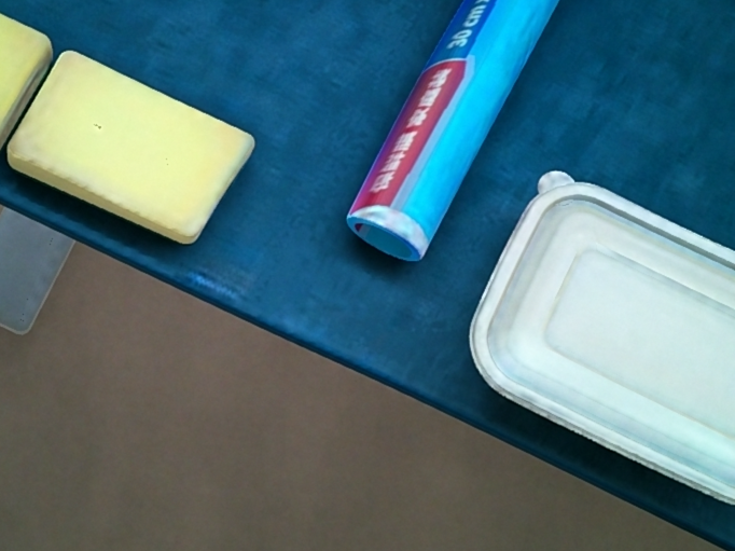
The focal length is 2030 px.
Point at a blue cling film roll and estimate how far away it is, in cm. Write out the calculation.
Location: (470, 99)
Opposite edges: (423, 69), (500, 109)
Apparent span = sqrt((500 - 423)^2 + (109 - 69)^2) = 87 px
Actual span ≈ 4.8 cm
Depth = focal length * actual span / apparent span = 2030 * 4.8 / 87 = 112.0 cm
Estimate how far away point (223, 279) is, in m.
1.097
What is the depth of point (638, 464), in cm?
109.3
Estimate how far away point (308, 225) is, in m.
1.109
